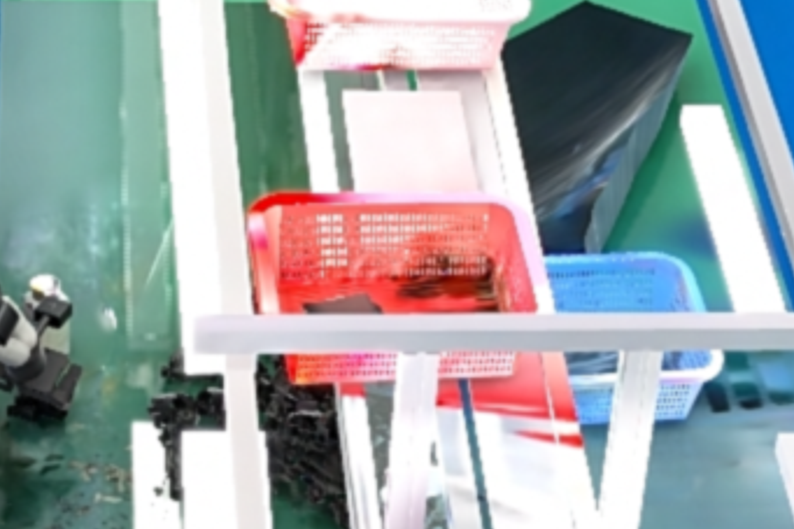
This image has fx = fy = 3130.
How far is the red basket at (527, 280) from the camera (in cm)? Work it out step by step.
True size ≈ 38.5 cm
Edge pixels: (251, 254), (539, 254)
Apparent size = 539 − 251 = 288 px
Depth = focal length × true size ÷ apparent size = 3130 × 38.5 ÷ 288 = 418.4 cm
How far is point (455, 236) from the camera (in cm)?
430.7
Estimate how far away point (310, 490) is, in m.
4.362
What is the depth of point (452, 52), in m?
4.745
